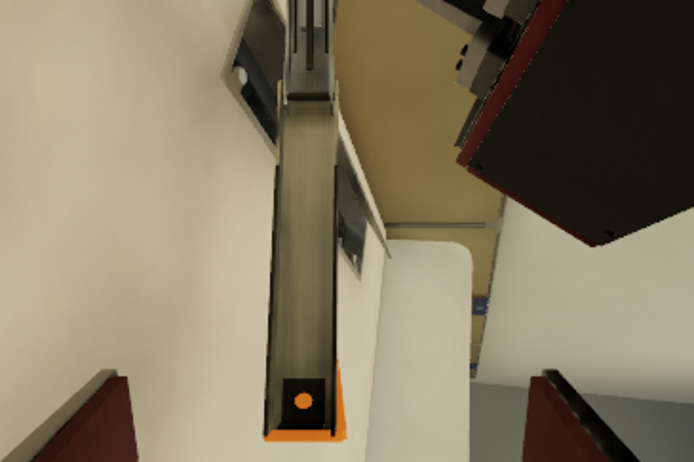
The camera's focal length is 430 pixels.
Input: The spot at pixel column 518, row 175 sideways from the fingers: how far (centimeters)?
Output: 7.5 centimeters to the right
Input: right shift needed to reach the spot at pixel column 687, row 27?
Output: yes
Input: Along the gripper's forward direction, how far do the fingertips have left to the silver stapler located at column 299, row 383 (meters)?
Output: roughly 0.006 meters
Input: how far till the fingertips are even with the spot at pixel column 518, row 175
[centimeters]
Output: roughly 9.3 centimeters
